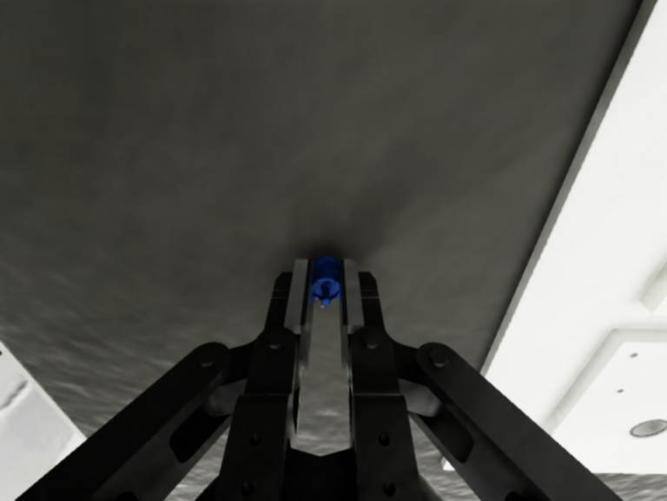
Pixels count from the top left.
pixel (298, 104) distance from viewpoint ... 11.3 cm
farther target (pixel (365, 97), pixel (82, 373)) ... pixel (82, 373)
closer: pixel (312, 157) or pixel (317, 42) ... pixel (317, 42)
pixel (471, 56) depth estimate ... 10.4 cm
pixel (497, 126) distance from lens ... 11.6 cm
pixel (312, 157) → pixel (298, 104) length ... 1.8 cm
